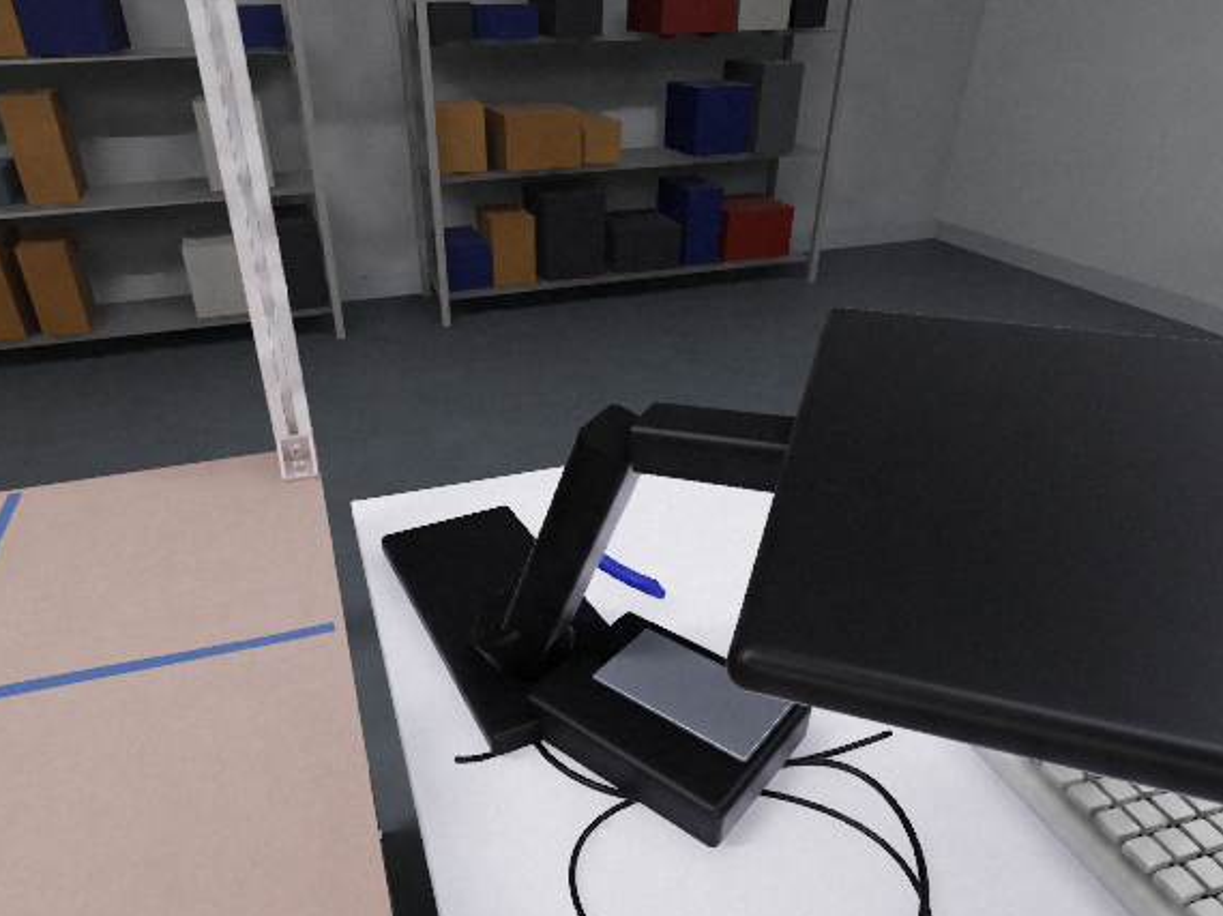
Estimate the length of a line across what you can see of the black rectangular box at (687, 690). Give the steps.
Real size ≈ 11.4 cm
Opposite edges: (618, 653), (769, 734)
Size in the image = √((769 - 618)² + (734 - 653)²) = 171 px
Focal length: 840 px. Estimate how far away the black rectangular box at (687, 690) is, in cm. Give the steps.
Depth = focal length × real size / size in the image = 840 × 11.4 / 171 = 56.0 cm
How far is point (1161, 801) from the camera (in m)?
0.47
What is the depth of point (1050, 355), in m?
0.46
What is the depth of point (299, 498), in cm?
65.3
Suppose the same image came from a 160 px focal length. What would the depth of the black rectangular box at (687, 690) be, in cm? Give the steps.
Depth = focal length × real size / size in the image = 160 × 11.4 / 171 = 10.7 cm
